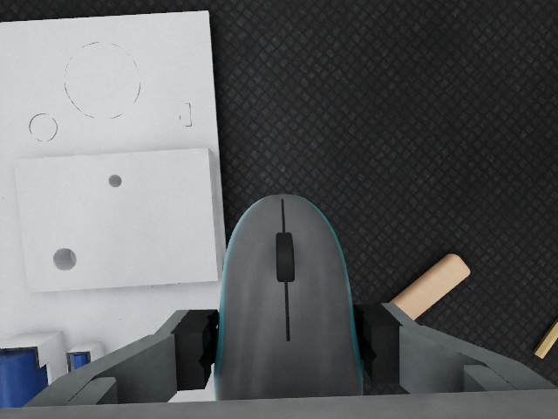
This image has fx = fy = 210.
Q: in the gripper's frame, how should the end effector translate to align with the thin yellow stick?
right: 23.5 cm / down: 7.5 cm

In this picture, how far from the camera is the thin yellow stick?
18.9 cm

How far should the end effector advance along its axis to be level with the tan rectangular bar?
9.4 cm

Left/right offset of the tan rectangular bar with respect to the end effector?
right: 13.3 cm

